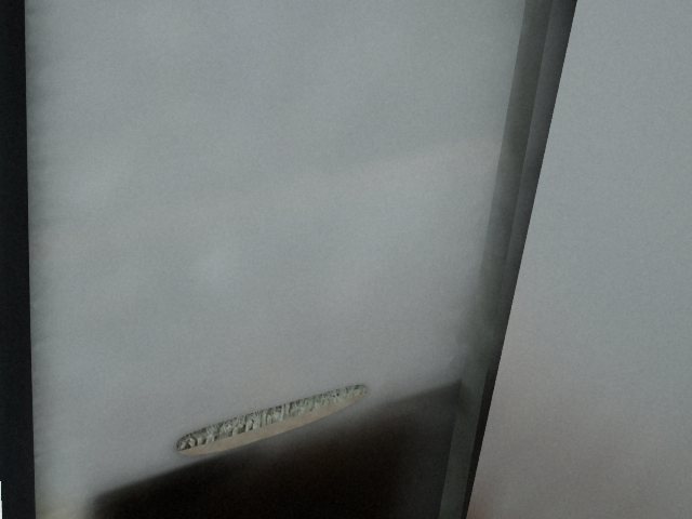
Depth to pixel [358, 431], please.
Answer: approx. 12.0ft
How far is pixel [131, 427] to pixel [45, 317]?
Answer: approx. 1.2ft
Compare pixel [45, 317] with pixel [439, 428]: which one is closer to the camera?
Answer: pixel [45, 317]
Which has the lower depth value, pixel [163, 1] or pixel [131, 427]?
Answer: pixel [163, 1]
